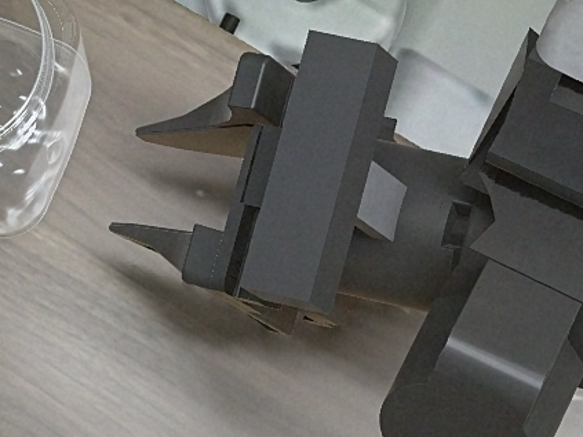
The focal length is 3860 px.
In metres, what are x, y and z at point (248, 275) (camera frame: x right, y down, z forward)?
(-0.014, 0.019, 1.288)

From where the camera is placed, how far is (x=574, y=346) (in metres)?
1.313

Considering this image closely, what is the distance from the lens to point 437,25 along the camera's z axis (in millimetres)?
2044

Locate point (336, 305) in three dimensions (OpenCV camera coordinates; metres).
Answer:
(0.017, 0.032, 1.404)

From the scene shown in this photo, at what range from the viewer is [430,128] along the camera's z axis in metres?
2.034

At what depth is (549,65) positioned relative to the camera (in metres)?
1.261

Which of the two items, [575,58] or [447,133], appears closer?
[575,58]

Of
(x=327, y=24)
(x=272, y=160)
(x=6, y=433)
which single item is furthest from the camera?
(x=327, y=24)

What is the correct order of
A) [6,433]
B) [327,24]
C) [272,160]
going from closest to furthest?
[272,160] → [6,433] → [327,24]

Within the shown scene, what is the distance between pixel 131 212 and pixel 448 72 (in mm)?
547

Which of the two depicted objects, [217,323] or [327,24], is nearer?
[217,323]

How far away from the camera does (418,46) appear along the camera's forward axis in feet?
6.700

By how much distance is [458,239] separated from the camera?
1352 millimetres

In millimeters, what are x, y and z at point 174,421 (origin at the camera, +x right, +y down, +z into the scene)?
(-46, 79, 1503)

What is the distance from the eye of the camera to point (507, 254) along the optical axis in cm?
130.0

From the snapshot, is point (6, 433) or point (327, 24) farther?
point (327, 24)

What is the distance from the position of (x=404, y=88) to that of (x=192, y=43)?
0.517m

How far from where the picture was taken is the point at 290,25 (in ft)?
6.604

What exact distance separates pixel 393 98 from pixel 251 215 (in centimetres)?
68.5

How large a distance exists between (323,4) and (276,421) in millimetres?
547

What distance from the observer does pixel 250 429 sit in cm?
150.2

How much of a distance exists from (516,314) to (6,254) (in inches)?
11.67

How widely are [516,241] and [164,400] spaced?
24.4 centimetres
